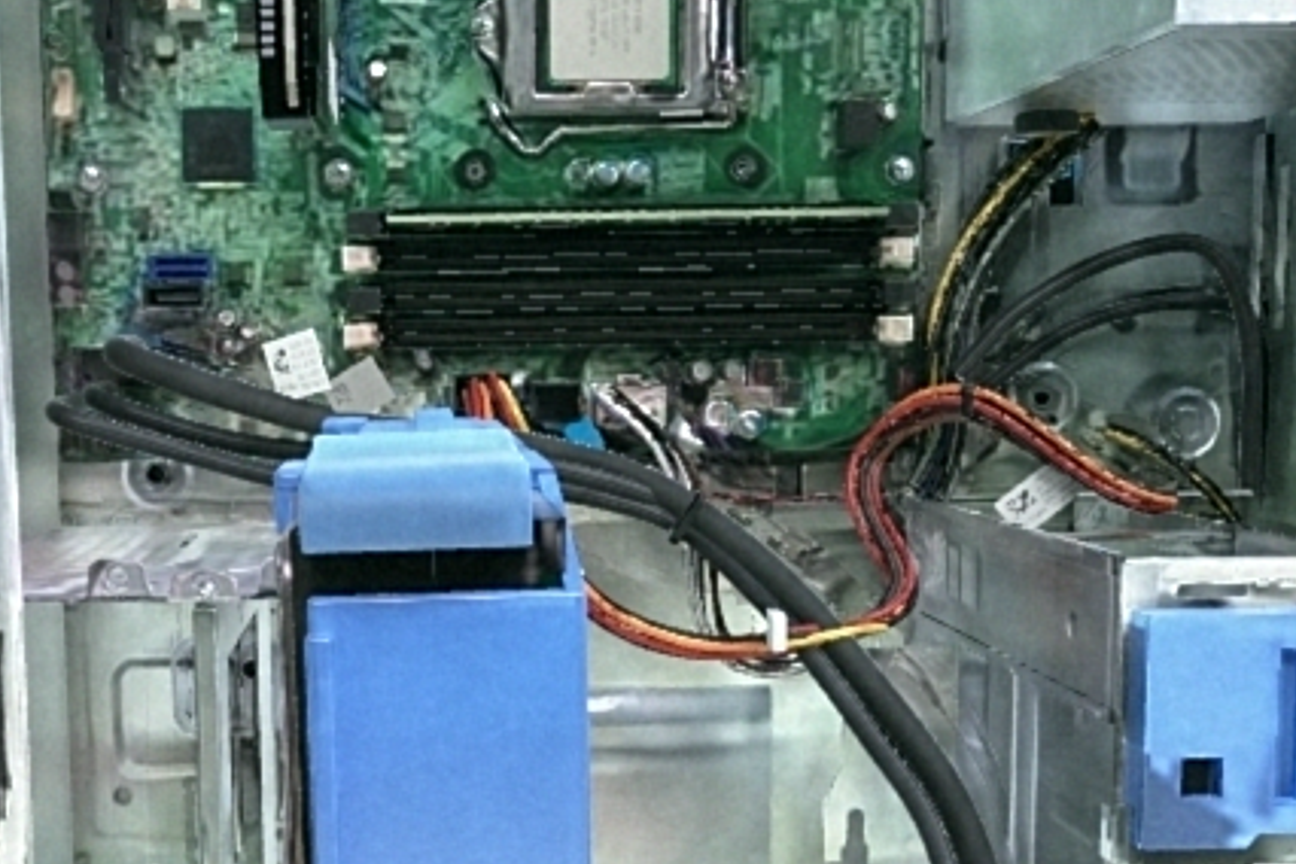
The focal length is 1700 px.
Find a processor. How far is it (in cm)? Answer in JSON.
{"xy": [637, 7], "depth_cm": 46.5}
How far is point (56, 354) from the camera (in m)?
0.482
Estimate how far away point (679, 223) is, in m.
0.470
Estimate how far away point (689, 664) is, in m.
0.503
